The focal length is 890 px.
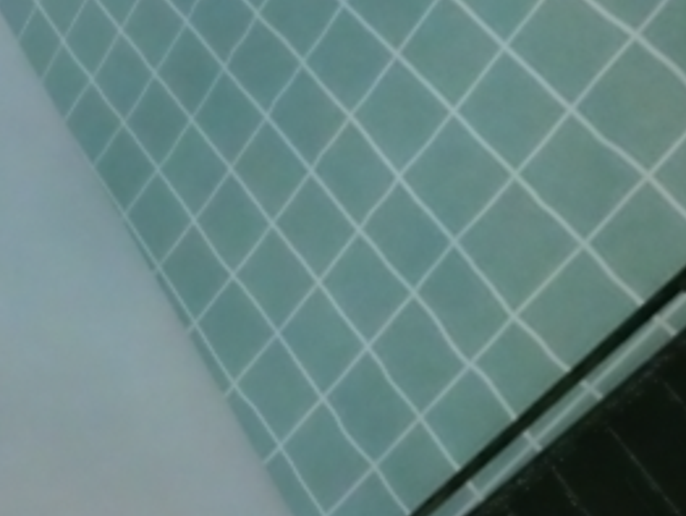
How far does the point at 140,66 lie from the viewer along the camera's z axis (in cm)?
60.3

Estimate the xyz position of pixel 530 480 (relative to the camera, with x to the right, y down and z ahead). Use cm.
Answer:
(7.8, 9.3, 36.6)

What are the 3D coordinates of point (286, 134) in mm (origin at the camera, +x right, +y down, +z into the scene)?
(-32, -70, 517)

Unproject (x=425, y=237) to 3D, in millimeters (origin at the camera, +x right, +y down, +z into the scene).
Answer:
(42, -10, 453)

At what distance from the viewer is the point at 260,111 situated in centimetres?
53.1

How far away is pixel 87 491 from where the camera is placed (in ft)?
1.39

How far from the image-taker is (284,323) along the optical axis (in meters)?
0.51

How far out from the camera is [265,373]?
1.692ft

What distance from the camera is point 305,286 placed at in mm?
501

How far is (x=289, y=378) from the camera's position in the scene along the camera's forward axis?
50.4 cm

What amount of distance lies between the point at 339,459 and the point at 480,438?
89mm

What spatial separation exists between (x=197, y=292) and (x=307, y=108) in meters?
0.14

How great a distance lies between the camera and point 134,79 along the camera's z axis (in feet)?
1.99

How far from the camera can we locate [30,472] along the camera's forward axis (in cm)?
41.2

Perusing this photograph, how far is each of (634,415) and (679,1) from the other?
0.18m
